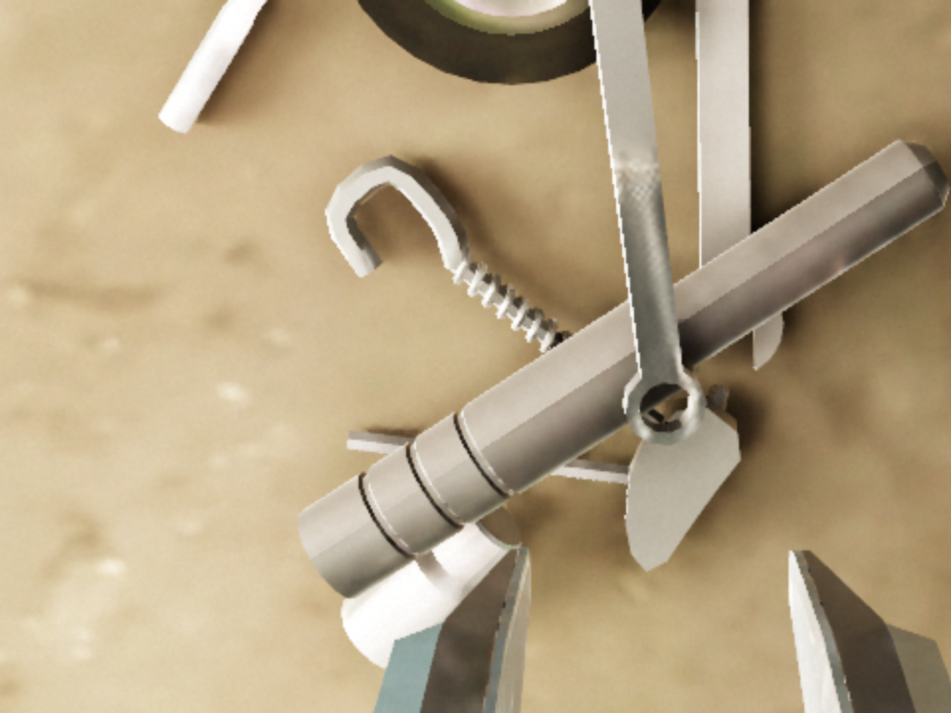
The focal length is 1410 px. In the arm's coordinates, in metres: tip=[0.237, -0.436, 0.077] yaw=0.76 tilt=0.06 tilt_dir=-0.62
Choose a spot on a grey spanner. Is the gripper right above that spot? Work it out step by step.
Grey spanner: pixel (646, 282)
Going straight down, the gripper lands at: (649, 374)
Error right in the image: about 0.000 m
Error up in the image: about 0.017 m
Image right, in the arm's axes = (cos(yaw), sin(yaw)) = (cos(0.76), sin(0.76)) = (0.725, 0.689)
Image up, in the arm's axes = (-sin(yaw), cos(yaw)) = (-0.689, 0.725)
Move = error right * image right + error up * image up = 0.000 * (0.725, 0.689) + 0.017 * (-0.689, 0.725) = (-0.012, 0.012) m
New position = tip + move = (0.237, -0.436) + (-0.012, 0.012) = (0.225, -0.424) m
Length of the move = sqrt((-0.012)^2 + 0.012^2) = 0.017 m
Lined up (within 0.02 m)? 0.017 < 0.02, so yes
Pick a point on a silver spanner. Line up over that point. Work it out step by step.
Silver spanner: pixel (716, 123)
Going straight down, the gripper lands at: (649, 374)
Error right in the image: about 0.012 m
Error up in the image: about 0.038 m
Image right, in the arm's axes = (cos(yaw), sin(yaw)) = (cos(0.76), sin(0.76)) = (0.725, 0.689)
Image up, in the arm's axes = (-sin(yaw), cos(yaw)) = (-0.689, 0.725)
Move = error right * image right + error up * image up = 0.012 * (0.725, 0.689) + 0.038 * (-0.689, 0.725) = (-0.017, 0.036) m
New position = tip + move = (0.237, -0.436) + (-0.017, 0.036) = (0.220, -0.400) m
Length of the move = sqrt((-0.017)^2 + 0.036^2) = 0.040 m
Lined up to begin with (within 0.02 m)? 0.040 >= 0.02, so no
